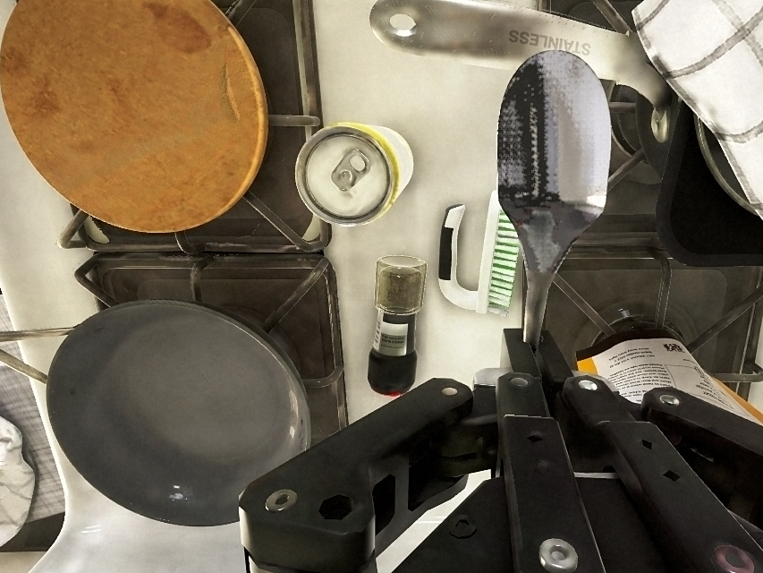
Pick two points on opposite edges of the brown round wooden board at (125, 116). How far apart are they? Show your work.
Real size ≈ 18.4 cm
Opposite edges: (7, 116), (268, 116)
Size in the image = 268 − 7 = 261 px
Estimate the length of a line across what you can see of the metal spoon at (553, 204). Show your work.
Real size ≈ 3.2 cm
Opposite edges: (500, 204), (605, 204)
Size in the image = 605 − 500 = 105 px
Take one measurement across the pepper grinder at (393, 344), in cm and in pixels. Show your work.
Real size ≈ 12.2 cm
Opposite edges: (388, 395), (402, 255)
Size in the image = √((402 − 388)² + (395 − 255)²) = 141 px
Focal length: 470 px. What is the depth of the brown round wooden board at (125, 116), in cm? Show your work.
Depth = focal length × real size / size in the image = 470 × 18.4 / 261 = 33.1 cm
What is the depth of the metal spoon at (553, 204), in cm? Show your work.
Depth = focal length × real size / size in the image = 470 × 3.2 / 105 = 14.3 cm
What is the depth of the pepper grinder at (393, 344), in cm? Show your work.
Depth = focal length × real size / size in the image = 470 × 12.2 / 141 = 40.7 cm
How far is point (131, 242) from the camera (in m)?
0.41
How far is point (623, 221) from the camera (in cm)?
42.6
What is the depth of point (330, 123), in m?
0.38
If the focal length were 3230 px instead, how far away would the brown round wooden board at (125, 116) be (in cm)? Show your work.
Depth = focal length × real size / size in the image = 3230 × 18.4 / 261 = 227.7 cm
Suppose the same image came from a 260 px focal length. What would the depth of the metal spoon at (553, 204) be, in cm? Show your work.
Depth = focal length × real size / size in the image = 260 × 3.2 / 105 = 7.9 cm
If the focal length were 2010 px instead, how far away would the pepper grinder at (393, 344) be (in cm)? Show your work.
Depth = focal length × real size / size in the image = 2010 × 12.2 / 141 = 173.9 cm
